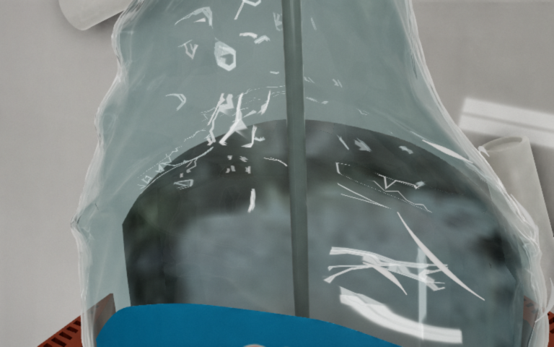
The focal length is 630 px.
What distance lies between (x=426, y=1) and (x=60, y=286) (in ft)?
0.734

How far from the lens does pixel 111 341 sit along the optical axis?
138 mm

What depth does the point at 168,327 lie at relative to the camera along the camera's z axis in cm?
12.9

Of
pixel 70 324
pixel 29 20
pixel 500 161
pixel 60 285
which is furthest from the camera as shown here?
pixel 60 285

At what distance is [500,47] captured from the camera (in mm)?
238

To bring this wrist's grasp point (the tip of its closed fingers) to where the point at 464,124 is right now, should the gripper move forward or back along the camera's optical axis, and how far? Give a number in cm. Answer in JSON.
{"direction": "forward", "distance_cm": 5.5}

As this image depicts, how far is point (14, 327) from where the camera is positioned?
340 millimetres

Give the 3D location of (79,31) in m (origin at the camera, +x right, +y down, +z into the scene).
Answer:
(-0.086, -0.062, 0.278)

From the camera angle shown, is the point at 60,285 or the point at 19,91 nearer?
the point at 19,91

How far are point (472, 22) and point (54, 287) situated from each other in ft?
0.774

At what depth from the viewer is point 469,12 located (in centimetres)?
23.7

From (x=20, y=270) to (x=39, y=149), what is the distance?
6.9 centimetres

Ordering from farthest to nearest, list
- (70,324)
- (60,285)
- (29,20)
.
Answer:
(60,285)
(29,20)
(70,324)

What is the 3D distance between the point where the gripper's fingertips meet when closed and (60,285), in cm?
17.5

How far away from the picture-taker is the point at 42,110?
0.966 ft

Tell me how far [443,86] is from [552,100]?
4.1 centimetres

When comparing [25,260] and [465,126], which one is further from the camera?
[25,260]

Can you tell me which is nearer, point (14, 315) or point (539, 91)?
point (539, 91)

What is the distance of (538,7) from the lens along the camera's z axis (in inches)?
9.08

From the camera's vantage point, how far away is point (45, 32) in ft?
0.924

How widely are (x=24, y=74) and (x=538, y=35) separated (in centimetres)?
22.0

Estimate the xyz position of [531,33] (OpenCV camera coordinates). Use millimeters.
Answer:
(94, -51, 234)

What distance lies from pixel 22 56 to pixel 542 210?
0.230 metres

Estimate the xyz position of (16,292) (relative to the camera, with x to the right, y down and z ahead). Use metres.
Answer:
(-0.136, 0.062, 0.332)

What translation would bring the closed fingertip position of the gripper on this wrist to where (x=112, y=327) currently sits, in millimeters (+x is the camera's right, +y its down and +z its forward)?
(-44, -8, -59)

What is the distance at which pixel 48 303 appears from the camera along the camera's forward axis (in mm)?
329

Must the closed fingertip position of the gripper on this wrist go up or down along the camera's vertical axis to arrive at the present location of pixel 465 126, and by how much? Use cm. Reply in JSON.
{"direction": "up", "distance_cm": 6.0}
